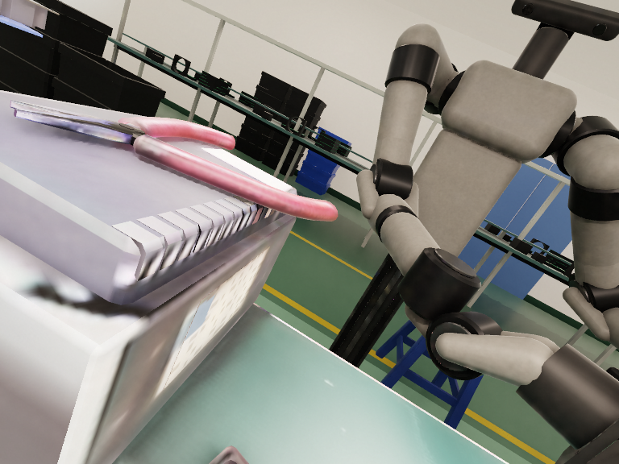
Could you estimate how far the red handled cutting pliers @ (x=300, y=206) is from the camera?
14.9 cm
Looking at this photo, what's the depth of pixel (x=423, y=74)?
53.8 cm
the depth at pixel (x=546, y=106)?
52.6 cm
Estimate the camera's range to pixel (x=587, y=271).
56.7 cm
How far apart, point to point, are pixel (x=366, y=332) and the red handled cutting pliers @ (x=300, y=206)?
80.4 cm
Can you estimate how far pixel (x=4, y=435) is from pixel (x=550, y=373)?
29.6 cm
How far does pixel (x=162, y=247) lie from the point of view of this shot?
8.2 cm
